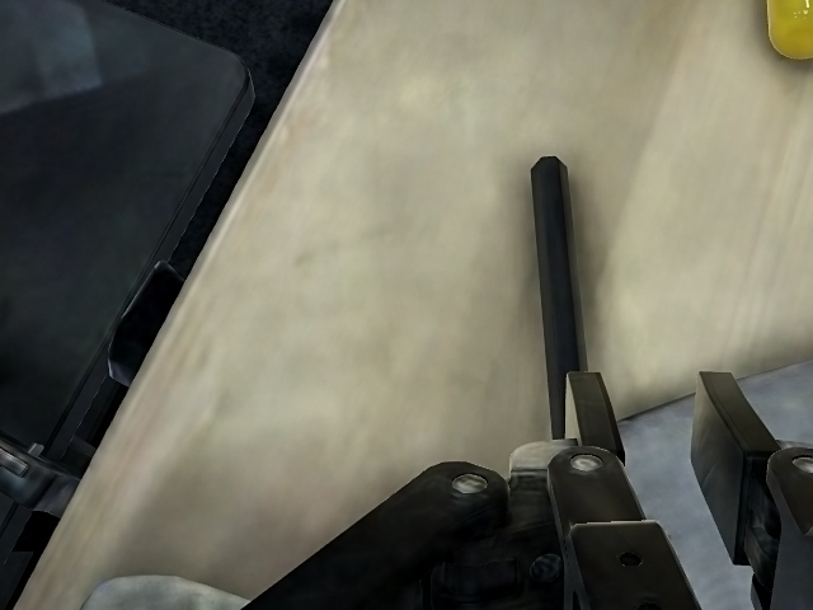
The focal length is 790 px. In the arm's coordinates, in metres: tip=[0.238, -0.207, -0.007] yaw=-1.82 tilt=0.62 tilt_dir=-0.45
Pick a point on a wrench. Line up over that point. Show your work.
Wrench: at (558, 324)
Spot straight below the gripper: (593, 437)
Error right in the image ≈ -0.010 m
Error up in the image ≈ 0.030 m
Image right, in the arm's axes = (cos(yaw), sin(yaw)) = (cos(-1.82), sin(-1.82)) = (-0.247, -0.969)
Image up, in the arm's axes = (-sin(yaw), cos(yaw)) = (0.969, -0.247)
Move = error right · image right + error up · image up = -0.010 · (-0.247, -0.969) + 0.030 · (0.969, -0.247) = (0.032, 0.002) m
Target = tip + move = (0.238, -0.207) + (0.032, 0.002) = (0.270, -0.205) m
Distance to move = √(0.032² + 0.002²) = 0.032 m
Lined up already (within 0.02 m)? 0.032 ≥ 0.02, so no
